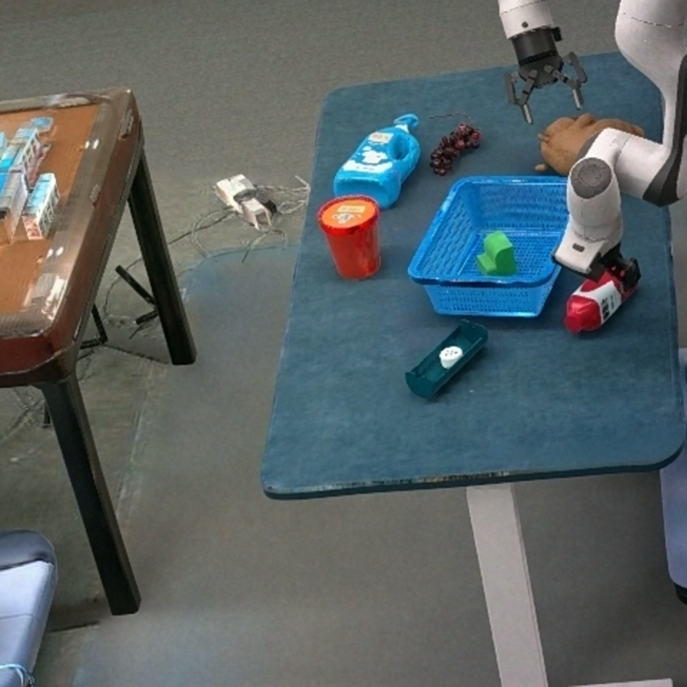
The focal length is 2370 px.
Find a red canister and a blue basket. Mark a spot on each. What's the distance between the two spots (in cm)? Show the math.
Red canister: pixel (358, 254), depth ~ 445.4 cm
Blue basket: pixel (445, 249), depth ~ 440.7 cm
Difference across the image ~ 16.0 cm
Depth difference = 445.4 - 440.7 = 4.7 cm
Distance = sqrt(difference across the image**2 + depth difference**2) = sqrt(16.0**2 + 4.7**2) = 16.7 cm
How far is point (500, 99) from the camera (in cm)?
495.6
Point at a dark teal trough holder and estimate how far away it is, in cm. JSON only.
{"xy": [434, 369], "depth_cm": 418.0}
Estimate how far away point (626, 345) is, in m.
4.141
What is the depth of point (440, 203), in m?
4.659
